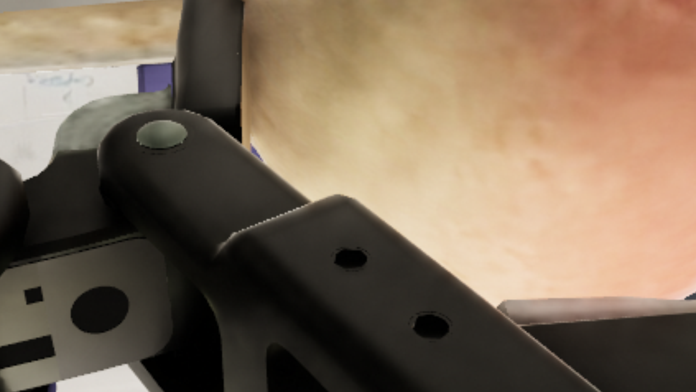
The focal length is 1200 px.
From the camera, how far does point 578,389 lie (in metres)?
0.08

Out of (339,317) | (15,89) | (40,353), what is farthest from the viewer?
(15,89)

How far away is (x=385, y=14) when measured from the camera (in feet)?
0.40

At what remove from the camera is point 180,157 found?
10.6 centimetres

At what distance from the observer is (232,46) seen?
0.13 m

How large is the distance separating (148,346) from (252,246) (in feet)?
0.10

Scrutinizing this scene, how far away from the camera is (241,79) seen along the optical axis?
123 millimetres

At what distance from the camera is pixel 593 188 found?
124 mm

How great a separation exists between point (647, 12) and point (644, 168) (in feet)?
0.05

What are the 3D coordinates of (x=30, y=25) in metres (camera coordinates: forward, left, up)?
(0.236, 0.063, 0.034)

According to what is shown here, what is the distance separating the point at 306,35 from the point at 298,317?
0.176 feet

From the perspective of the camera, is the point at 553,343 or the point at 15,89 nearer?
the point at 553,343

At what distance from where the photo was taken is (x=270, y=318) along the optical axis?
8.7 centimetres

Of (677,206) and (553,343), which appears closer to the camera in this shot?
(553,343)

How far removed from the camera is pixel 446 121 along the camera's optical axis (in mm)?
124

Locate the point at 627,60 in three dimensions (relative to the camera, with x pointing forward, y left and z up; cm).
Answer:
(11.8, -2.7, 1.3)

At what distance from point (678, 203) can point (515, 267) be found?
0.061 feet

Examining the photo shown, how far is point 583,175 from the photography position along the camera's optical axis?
0.12m

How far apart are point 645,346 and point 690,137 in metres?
0.04

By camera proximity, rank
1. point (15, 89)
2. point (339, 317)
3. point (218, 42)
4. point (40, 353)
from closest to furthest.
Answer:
1. point (339, 317)
2. point (40, 353)
3. point (218, 42)
4. point (15, 89)

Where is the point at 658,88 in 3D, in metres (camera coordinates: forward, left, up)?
(0.119, -0.030, 0.011)
